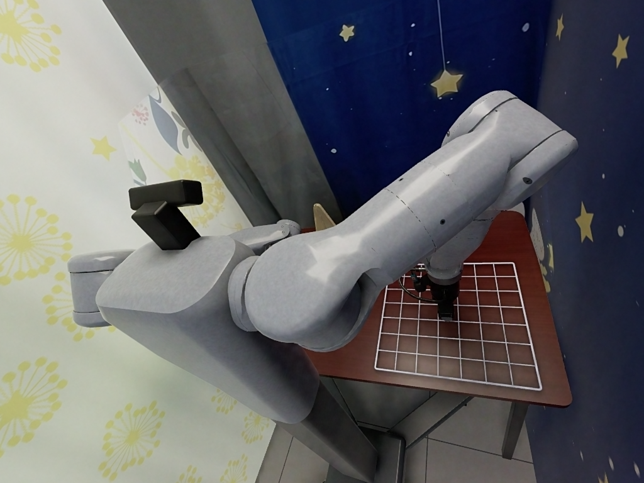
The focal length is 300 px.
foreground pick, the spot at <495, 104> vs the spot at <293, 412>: the spot at <495, 104>
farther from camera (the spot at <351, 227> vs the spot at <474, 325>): the spot at <474, 325>
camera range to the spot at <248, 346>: 38.5 centimetres
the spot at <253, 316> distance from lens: 30.6 centimetres
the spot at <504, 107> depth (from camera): 31.7 centimetres
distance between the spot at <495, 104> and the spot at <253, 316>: 34.1 centimetres
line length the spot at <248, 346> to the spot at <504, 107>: 40.6 centimetres
